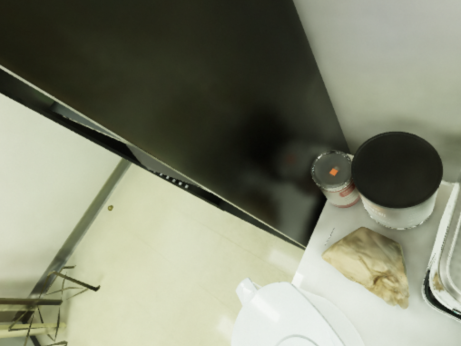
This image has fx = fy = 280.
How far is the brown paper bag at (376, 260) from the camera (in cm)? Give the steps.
Real size: about 11.3 cm
Edges: (361, 285), (391, 238)
Apparent size = sqrt((391 - 361)^2 + (285 - 238)^2) = 56 px
Distance = focal length * real size / apparent size = 280 * 11.3 / 56 = 56.5 cm
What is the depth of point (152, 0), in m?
0.26
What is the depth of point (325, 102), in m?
0.61
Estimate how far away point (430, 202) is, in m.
0.52
